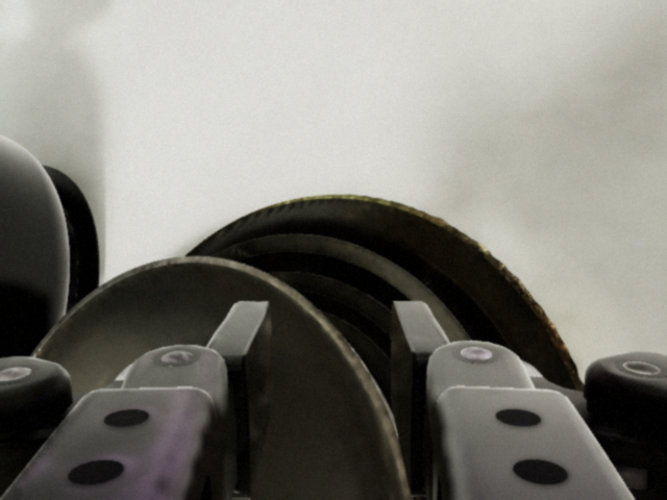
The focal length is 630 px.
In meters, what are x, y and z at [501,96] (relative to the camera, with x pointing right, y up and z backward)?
(0.064, 0.058, -0.240)

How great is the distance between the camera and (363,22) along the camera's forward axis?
0.286m

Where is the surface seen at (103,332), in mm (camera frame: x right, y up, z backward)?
(-97, -35, -265)

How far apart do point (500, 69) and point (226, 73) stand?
14.7 centimetres

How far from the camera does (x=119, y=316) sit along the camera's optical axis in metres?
0.261

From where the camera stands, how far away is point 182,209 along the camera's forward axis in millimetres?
316

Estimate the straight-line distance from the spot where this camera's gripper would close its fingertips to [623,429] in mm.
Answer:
65

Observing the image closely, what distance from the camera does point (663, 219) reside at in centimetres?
19.8

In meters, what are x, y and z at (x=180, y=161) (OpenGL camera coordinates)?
(-0.079, 0.046, -0.326)

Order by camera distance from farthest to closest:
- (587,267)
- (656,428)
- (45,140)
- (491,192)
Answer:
(45,140)
(491,192)
(587,267)
(656,428)

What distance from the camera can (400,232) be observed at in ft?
0.794

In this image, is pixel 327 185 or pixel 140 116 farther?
pixel 140 116

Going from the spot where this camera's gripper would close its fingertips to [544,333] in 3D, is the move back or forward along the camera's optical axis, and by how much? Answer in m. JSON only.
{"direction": "forward", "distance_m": 0.079}

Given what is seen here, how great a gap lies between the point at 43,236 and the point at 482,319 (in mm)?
211

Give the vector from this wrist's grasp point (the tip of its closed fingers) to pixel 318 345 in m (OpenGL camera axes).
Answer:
(-0.004, -0.012, -0.089)

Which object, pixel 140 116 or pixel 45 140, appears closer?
pixel 140 116

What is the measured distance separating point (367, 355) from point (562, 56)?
130mm

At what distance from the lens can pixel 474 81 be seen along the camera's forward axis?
248mm

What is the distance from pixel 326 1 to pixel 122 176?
0.145 meters

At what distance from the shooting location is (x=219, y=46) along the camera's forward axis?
335 mm

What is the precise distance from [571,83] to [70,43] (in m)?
0.330

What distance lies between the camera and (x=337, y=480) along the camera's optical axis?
21.3cm

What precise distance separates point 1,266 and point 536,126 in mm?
233

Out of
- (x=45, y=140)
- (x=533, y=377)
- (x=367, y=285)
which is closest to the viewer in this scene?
(x=533, y=377)

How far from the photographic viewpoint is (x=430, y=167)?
247mm

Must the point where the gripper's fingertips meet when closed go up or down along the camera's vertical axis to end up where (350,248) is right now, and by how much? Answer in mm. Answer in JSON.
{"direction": "up", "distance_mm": 21}

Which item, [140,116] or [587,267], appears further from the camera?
[140,116]
